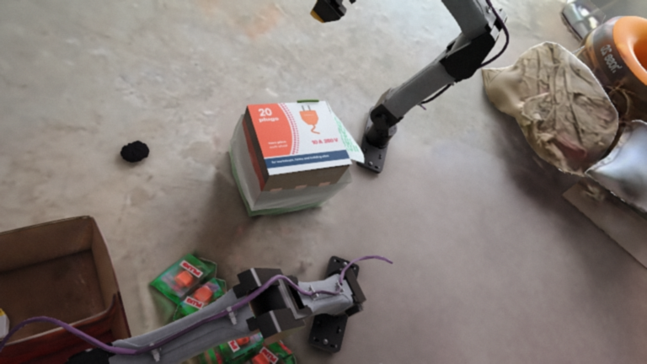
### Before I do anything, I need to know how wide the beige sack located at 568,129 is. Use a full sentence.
The estimated width of the beige sack located at 568,129 is 38 cm.

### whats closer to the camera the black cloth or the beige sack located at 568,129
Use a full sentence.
In the depth comparison of the black cloth and the beige sack located at 568,129, the closer one is the black cloth.

